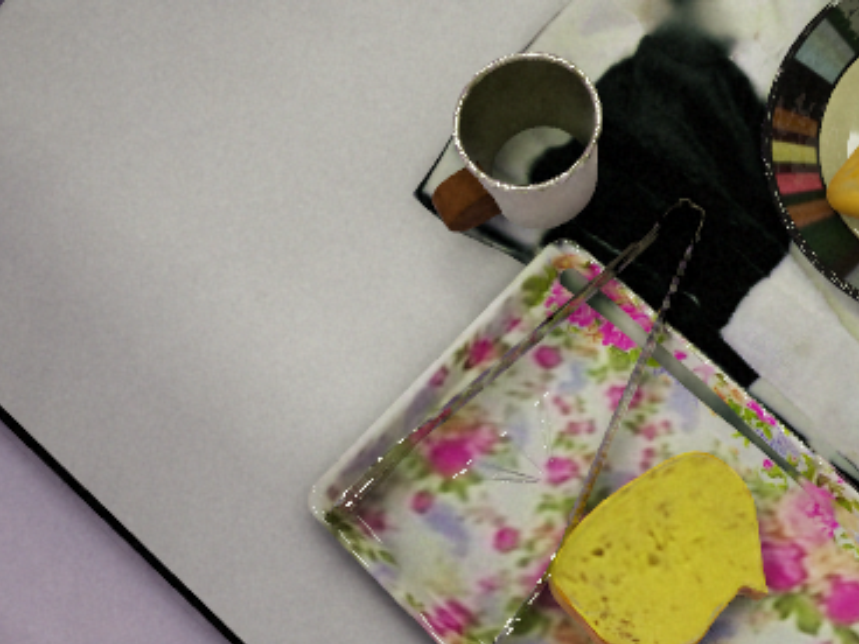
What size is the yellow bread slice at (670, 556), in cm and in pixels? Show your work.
True span ≈ 11.4 cm
Edges: (577, 622), (753, 499)
Apparent span = √((753 − 577)² + (622 − 499)²) = 215 px
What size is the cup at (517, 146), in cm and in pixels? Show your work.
True span ≈ 9.5 cm
Edges: (517, 54), (517, 223)
Apparent span = 223 − 54 = 169 px
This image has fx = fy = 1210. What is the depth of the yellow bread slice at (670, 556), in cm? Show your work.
Distance = focal length × true span / apparent span = 1210 × 11.4 / 215 = 64.2 cm
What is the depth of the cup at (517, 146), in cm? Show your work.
Distance = focal length × true span / apparent span = 1210 × 9.5 / 169 = 68.0 cm
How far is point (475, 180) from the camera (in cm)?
67.3
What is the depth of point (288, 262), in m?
0.743
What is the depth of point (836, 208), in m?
0.669
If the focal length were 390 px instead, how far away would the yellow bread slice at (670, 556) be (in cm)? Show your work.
Distance = focal length × true span / apparent span = 390 × 11.4 / 215 = 20.7 cm
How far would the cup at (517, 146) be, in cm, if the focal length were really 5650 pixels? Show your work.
Distance = focal length × true span / apparent span = 5650 × 9.5 / 169 = 317.6 cm
